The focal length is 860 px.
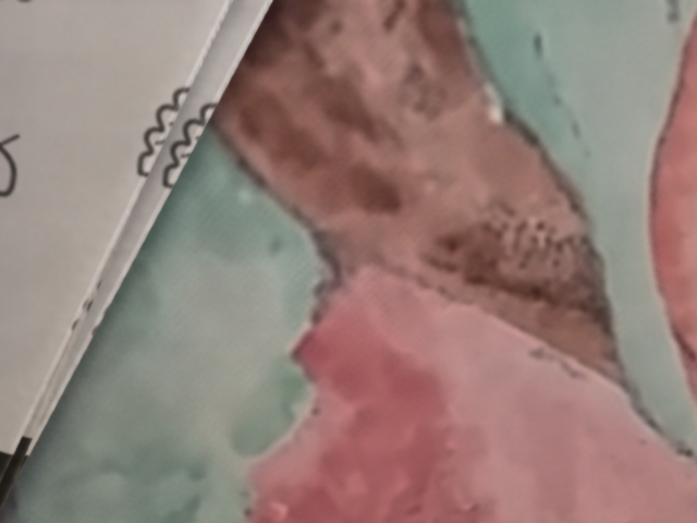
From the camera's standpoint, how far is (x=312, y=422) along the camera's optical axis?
0.493 feet

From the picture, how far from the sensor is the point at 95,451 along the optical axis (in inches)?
5.81

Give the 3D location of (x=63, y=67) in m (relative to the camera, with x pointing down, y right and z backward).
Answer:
(-0.027, -0.040, -0.122)

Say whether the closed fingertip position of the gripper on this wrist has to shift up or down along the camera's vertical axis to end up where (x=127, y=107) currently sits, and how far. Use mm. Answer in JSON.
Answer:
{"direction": "up", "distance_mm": 31}

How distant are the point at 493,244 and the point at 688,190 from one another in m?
0.035

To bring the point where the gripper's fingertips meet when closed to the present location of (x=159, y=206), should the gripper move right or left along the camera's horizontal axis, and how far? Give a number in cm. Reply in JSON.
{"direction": "left", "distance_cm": 2.6}

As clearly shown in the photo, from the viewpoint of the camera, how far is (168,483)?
0.495 feet

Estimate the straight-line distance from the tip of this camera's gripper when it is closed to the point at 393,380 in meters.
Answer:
0.065

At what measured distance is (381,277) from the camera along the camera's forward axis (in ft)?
0.471

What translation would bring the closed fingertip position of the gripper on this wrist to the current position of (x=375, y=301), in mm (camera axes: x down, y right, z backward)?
(-2, 8, -58)

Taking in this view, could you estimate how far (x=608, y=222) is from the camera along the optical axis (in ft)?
0.475

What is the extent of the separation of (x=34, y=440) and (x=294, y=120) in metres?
0.067

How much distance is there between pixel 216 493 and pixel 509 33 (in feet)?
0.304

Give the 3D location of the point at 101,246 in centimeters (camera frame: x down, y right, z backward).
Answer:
(-0.2, -3.7, -13.0)

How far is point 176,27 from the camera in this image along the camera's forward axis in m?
0.121

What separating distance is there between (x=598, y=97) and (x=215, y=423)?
8.4 cm

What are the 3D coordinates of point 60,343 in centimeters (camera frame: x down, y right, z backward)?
(1.3, -4.5, -13.4)

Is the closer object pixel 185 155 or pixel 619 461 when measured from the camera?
pixel 185 155

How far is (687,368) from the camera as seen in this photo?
0.508 feet

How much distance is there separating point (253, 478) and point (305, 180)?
54 millimetres

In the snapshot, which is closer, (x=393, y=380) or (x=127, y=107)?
(x=127, y=107)

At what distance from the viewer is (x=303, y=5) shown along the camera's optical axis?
0.129m

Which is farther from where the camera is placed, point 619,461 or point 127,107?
point 619,461

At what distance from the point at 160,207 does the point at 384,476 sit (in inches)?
2.49

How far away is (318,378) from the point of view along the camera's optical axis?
0.485ft
